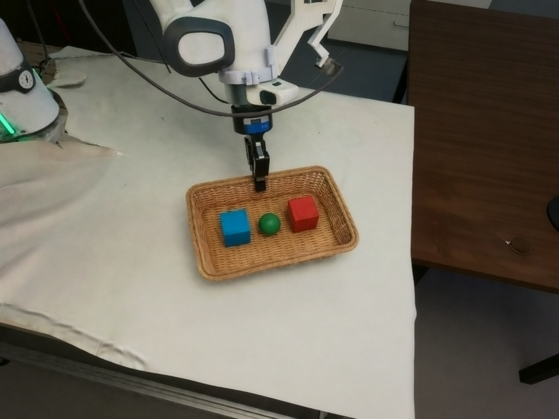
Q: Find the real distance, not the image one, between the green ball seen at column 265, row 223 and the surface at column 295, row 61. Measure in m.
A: 2.003 m.
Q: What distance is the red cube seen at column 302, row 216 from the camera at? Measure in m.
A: 0.721 m.
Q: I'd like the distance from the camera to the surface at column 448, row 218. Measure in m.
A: 0.866 m.
